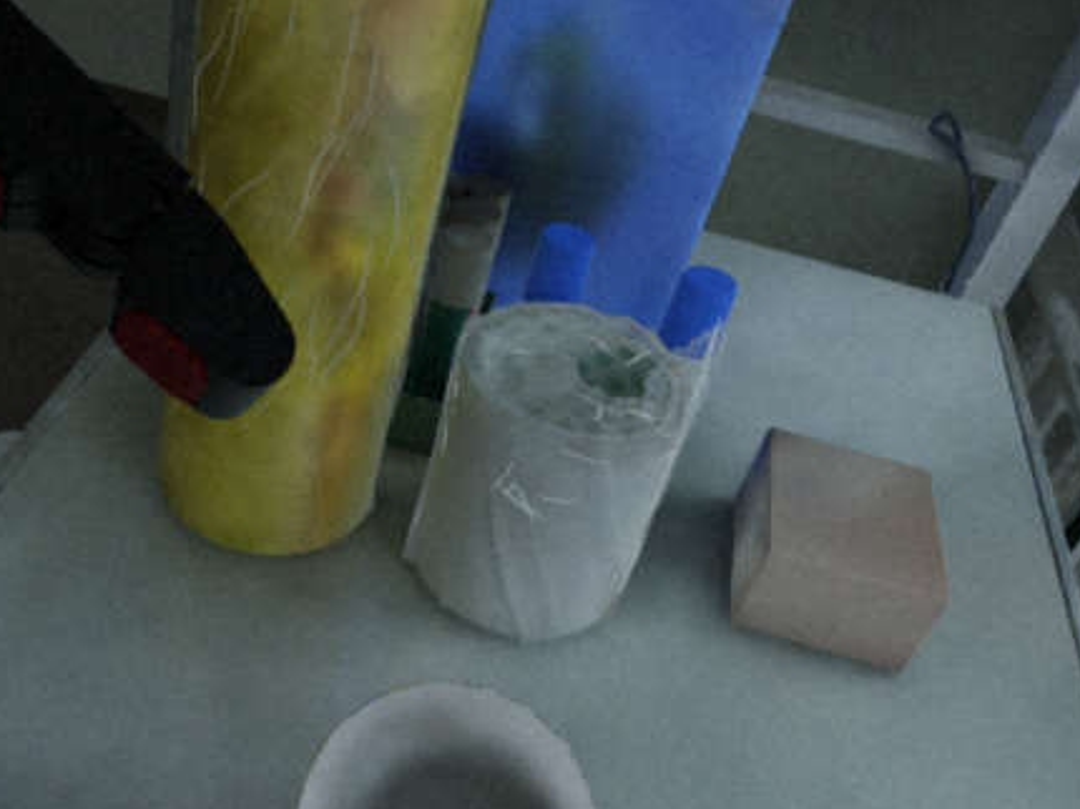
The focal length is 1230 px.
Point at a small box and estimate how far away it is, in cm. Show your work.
Location: (810, 553)
Opposite edges: (733, 520), (946, 581)
Size in the image = √((946 − 733)² + (581 − 520)²) = 222 px
True size ≈ 9.9 cm
Distance = focal length × true size / size in the image = 1230 × 9.9 / 222 = 54.9 cm
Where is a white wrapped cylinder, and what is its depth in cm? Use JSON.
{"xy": [591, 453], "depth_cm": 44.0}
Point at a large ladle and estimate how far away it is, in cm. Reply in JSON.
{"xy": [478, 782], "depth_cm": 40.7}
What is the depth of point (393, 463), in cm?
58.3
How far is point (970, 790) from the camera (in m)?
0.49
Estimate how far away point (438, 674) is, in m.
0.49
